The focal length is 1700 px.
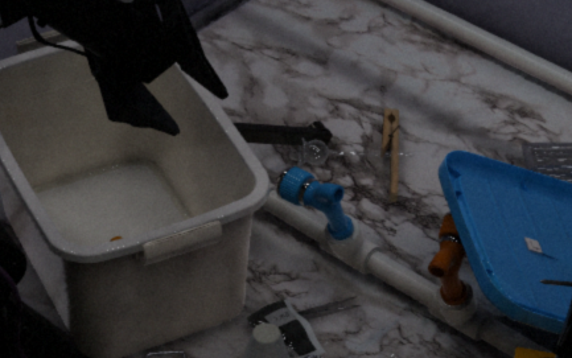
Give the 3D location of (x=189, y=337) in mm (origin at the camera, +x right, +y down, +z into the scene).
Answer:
(-101, 166, 1789)

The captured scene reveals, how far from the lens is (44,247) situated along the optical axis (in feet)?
5.726

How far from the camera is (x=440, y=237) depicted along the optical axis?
1728mm

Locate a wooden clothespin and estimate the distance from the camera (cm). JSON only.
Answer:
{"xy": [390, 116], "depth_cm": 205.2}

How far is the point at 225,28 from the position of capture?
7.230 ft

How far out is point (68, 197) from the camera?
194.6 cm

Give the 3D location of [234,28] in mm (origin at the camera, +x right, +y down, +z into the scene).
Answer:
(-67, -195, 2204)

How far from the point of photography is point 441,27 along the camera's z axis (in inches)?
85.92

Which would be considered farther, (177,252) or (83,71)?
(83,71)

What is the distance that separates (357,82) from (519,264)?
1.650 feet

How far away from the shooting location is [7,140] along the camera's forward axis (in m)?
1.894

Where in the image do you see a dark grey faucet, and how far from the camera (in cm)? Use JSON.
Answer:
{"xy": [309, 135], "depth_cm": 199.0}

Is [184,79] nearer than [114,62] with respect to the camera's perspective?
No

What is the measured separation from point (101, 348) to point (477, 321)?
1.276 feet

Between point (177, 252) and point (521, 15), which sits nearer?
point (177, 252)

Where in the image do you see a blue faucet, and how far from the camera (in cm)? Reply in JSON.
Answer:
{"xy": [320, 197], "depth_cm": 176.4}

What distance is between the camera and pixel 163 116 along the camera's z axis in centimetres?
166.9

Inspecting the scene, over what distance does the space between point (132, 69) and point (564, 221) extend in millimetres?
501

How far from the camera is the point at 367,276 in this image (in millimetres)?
1861

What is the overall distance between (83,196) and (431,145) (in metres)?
0.417

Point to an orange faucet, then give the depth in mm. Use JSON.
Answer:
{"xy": [452, 252], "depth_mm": 1696}
